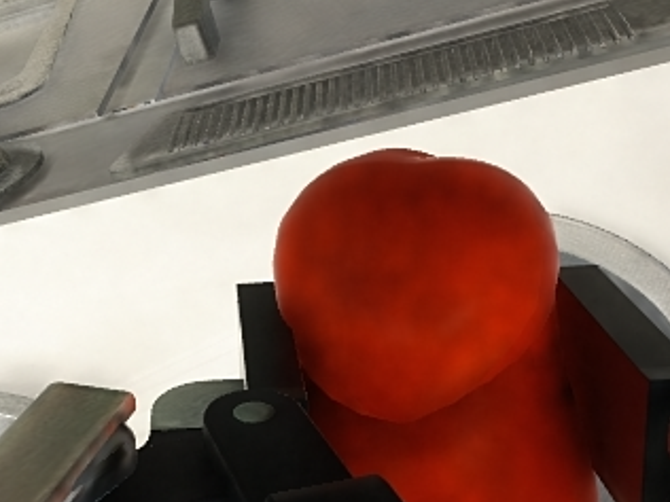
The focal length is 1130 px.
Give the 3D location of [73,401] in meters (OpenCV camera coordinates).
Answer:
(-0.028, 0.016, 0.119)

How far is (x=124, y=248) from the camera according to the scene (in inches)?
14.48

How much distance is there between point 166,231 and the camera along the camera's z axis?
0.36m

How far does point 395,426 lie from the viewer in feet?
0.49

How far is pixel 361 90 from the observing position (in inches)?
15.18

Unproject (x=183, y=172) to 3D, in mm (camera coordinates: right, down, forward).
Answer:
(-49, -25, 360)

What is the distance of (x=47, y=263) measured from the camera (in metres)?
0.37

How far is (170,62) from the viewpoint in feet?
1.60

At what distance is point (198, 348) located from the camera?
1.270ft

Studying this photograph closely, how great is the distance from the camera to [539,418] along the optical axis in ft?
0.50

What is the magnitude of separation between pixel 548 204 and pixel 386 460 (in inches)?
8.61

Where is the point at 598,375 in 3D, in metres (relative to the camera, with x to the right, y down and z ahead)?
(0.034, 0.016, 0.154)

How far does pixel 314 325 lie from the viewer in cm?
14.9

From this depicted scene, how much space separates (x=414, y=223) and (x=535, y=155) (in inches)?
8.20
